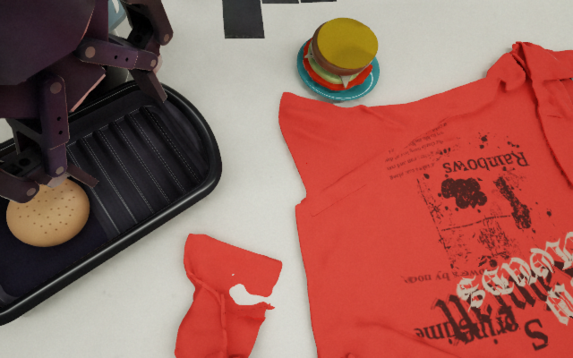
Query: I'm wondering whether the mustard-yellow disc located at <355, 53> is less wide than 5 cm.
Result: No
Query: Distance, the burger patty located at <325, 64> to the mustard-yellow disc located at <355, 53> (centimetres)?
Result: About 3.5 cm
